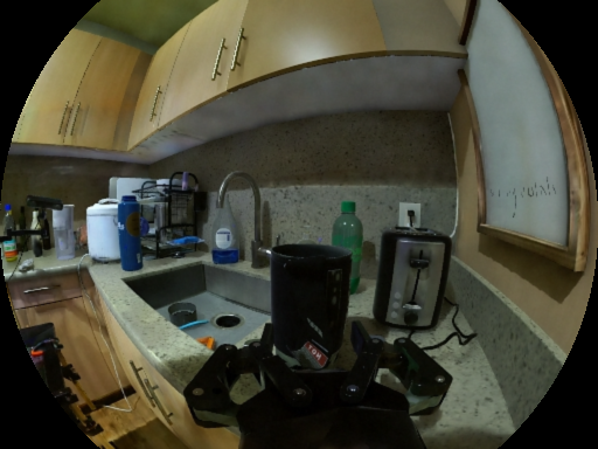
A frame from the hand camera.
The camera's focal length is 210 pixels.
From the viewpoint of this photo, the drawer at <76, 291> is 0.502 meters away.
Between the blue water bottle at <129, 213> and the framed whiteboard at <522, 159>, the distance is 1.015 meters.
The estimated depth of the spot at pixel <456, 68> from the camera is 0.290 meters.
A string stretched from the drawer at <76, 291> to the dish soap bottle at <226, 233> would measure 0.818 meters.
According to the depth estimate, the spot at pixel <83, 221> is 0.849 meters from the camera.
